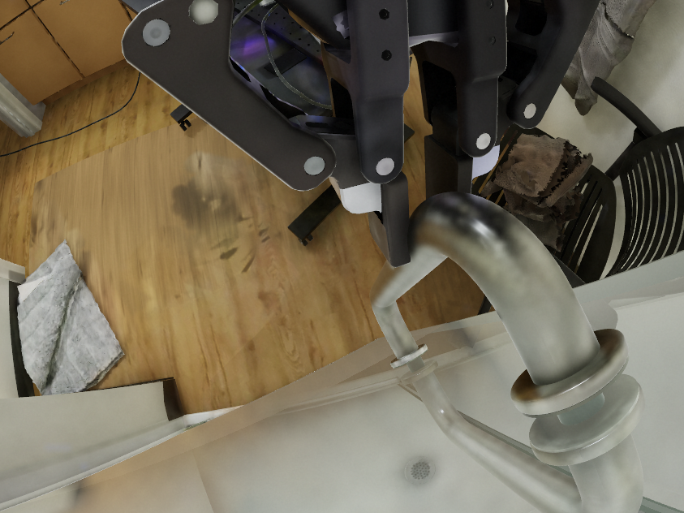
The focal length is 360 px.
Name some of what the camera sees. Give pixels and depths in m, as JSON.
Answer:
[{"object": "brown towel", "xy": [529, 191], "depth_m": 0.652}, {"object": "black chair", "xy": [594, 189], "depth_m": 0.809}, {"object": "bath mat", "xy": [73, 359], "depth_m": 1.130}]

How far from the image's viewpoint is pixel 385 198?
103 mm

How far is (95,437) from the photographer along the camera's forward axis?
0.624 m

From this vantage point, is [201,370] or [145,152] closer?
[201,370]

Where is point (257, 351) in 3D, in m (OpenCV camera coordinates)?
(-0.291, 0.324, 1.171)

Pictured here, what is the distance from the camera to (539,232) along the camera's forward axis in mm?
735

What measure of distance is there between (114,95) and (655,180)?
2213 mm

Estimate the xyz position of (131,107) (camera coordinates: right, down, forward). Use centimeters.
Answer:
(-104.5, -72.6, 144.1)

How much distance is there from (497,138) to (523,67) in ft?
0.092

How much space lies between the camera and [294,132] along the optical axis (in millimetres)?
76

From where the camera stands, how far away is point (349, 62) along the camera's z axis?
74 mm

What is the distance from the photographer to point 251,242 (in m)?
1.266

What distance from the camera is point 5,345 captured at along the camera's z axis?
1.008 meters

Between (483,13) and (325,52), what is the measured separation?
4.4 cm

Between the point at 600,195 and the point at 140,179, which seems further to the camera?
the point at 140,179

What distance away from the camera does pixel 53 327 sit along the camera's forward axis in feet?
3.646

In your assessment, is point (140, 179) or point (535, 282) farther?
point (140, 179)

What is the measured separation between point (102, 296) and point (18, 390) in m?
0.627
